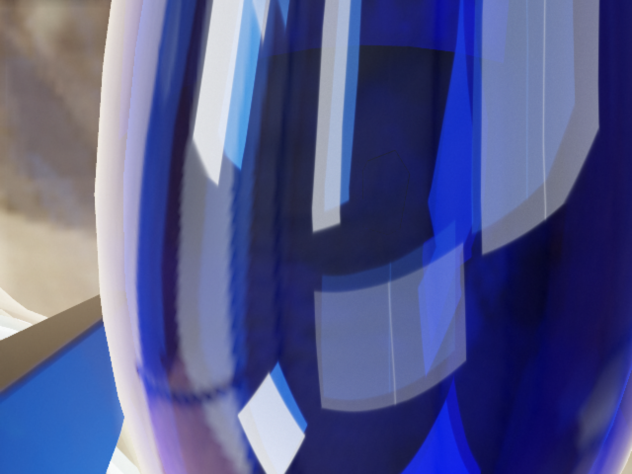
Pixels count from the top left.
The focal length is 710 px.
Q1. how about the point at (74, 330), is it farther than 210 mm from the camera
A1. no

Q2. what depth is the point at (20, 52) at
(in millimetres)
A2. 105 mm

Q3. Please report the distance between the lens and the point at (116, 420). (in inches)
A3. 3.8 in

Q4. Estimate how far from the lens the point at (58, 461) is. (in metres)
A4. 0.080 m

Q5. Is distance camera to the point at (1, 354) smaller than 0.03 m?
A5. no

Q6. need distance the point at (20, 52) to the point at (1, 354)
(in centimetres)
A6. 4.9 cm

